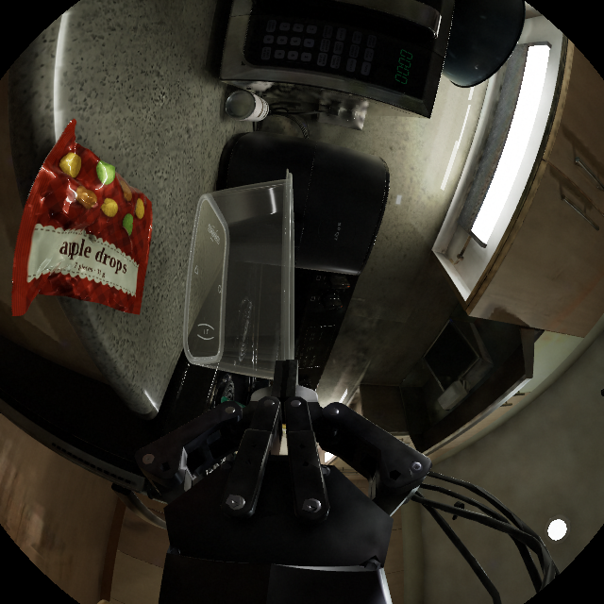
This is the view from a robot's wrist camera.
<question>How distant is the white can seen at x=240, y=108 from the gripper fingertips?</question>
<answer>15.2 inches.</answer>
